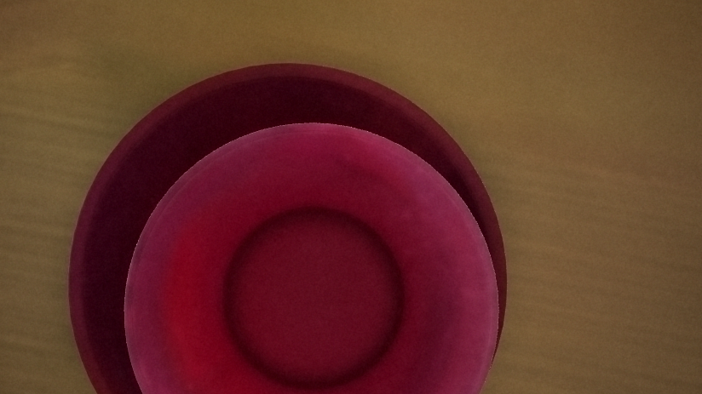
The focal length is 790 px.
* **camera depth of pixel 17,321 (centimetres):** 26.4
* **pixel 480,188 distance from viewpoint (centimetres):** 21.5
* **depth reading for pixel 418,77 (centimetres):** 27.7
